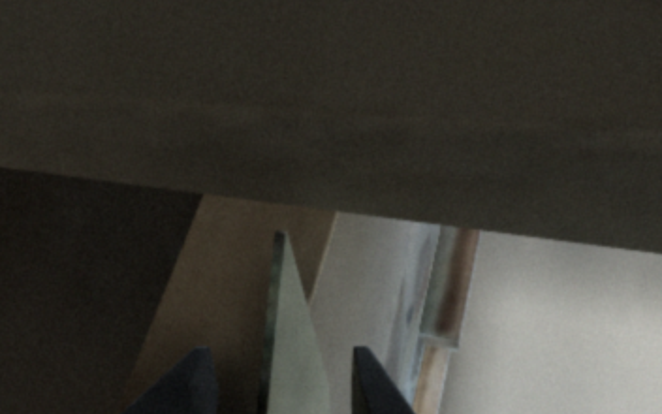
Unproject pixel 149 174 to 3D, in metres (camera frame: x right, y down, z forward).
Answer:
(-0.025, -0.004, 0.070)

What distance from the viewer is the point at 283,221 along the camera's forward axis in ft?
0.399

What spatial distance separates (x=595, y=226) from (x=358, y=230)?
0.089 metres

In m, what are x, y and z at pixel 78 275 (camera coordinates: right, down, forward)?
(-0.264, 0.076, 0.508)

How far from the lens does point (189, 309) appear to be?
11.5cm

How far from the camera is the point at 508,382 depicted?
364 mm

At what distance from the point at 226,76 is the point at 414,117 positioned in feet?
0.068

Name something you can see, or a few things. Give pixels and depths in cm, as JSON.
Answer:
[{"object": "long pointed shard", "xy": [298, 371], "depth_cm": 9.8}, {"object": "narrow upright strip", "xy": [452, 294], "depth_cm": 30.0}]

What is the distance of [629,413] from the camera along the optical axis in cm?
33.7

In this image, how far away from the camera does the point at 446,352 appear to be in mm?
342

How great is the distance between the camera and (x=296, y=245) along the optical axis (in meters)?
0.117

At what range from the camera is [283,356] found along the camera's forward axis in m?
0.090

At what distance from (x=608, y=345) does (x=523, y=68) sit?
389mm

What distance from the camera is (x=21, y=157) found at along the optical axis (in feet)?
0.252

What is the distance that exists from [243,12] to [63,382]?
496 mm
